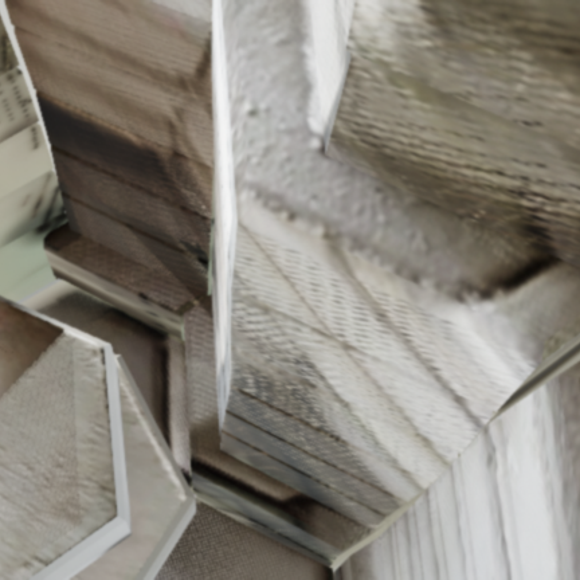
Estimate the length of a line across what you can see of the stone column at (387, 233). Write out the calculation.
True size ≈ 15.0 cm
Edge pixels: (218, 104), (558, 363)
Size in pixels = √((558 - 218)² + (363 - 104)²) = 427 px
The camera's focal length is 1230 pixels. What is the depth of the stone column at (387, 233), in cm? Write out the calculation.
Distance = focal length · true size / size in pixels = 1230 · 15.0 / 427 = 43.2 cm
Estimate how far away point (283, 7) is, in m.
0.452
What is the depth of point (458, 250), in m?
0.420
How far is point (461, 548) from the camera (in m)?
0.560
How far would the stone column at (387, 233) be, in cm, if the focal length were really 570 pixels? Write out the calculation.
Distance = focal length · true size / size in pixels = 570 · 15.0 / 427 = 20.0 cm
